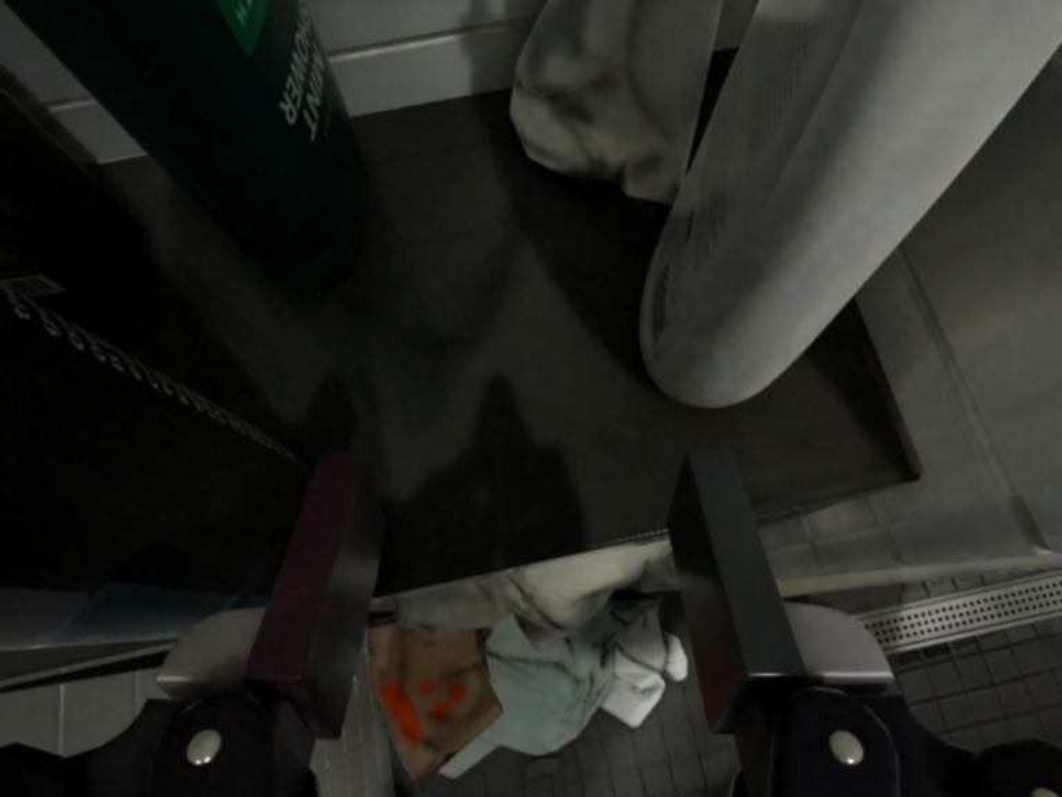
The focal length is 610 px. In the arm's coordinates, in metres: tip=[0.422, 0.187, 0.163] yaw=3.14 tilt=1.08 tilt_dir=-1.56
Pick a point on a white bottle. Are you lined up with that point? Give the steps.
White bottle: pixel (809, 121)
Spot straight below the gripper: (537, 534)
Error right in the picture: about 0.046 m
Error up in the picture: about 0.049 m
Picture right, in the arm's axes = (cos(yaw), sin(yaw)) = (cos(3.14), sin(3.14)) = (-1.000, 0.002)
Picture up, in the arm's axes = (-sin(yaw), cos(yaw)) = (-0.002, -1.000)
Move = error right * picture right + error up * picture up = 0.046 * (-1.000, 0.002) + 0.049 * (-0.002, -1.000) = (-0.046, -0.049) m
Target = tip + move = (0.422, 0.187) + (-0.046, -0.049) = (0.376, 0.138) m
Length of the move = sqrt((-0.046)^2 + (-0.049)^2) = 0.067 m
Lined up (within 0.02 m)? 0.067 >= 0.02, so no
